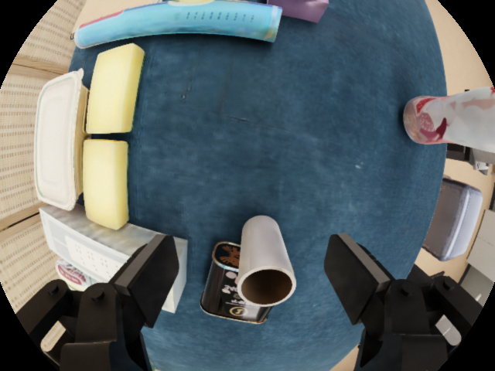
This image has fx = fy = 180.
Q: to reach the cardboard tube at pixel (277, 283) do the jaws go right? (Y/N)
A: Y
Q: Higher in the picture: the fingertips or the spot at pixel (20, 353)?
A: In the picture, the fingertips appear higher than the spot at pixel (20, 353).
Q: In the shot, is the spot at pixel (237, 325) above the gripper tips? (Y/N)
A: N.
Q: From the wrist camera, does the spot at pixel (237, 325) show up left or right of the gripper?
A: Left for the spot at pixel (237, 325).
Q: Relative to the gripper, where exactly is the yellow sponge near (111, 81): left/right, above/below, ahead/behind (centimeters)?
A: 15.8 cm to the left, 13.0 cm up and 10.0 cm forward.
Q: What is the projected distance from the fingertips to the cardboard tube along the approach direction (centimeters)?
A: Approx. 5.4 cm.
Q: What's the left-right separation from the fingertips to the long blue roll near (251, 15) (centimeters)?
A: That's 0.2 cm to the right.
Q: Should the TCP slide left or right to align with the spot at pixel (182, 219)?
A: My answer: left.
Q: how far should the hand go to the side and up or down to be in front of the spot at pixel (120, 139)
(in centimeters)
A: Go 16.9 cm to the left and 6.0 cm up.
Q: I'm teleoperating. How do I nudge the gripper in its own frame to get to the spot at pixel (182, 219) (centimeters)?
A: The hand-frame displacement from the fingertips to the spot at pixel (182, 219) is 8.4 cm to the left, 4.6 cm down and 13.1 cm forward.
